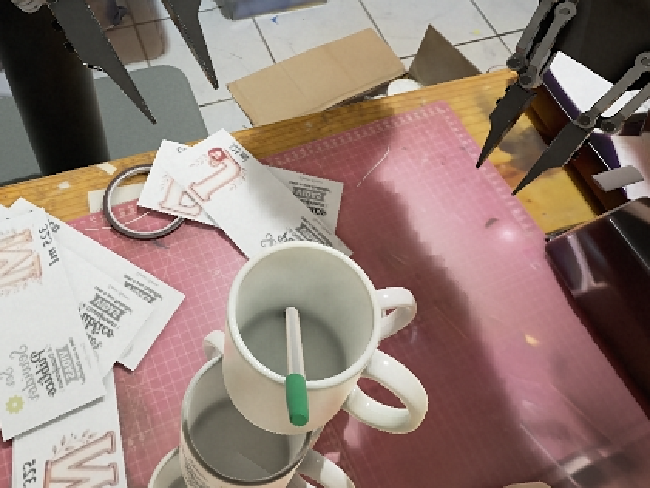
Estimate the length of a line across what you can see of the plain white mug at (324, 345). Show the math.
Actual size ≈ 10.7 cm
Edge pixels: (323, 245), (325, 423)
Size in pixels = √((325 - 323)² + (423 - 245)²) = 178 px
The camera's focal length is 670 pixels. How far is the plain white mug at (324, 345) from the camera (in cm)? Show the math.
Distance = focal length · actual size / size in pixels = 670 · 10.7 / 178 = 40.3 cm
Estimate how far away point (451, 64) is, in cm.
140.6
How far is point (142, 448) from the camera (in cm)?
58.3
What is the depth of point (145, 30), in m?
1.961
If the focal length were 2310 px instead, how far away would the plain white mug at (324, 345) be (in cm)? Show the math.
Distance = focal length · actual size / size in pixels = 2310 · 10.7 / 178 = 138.9 cm
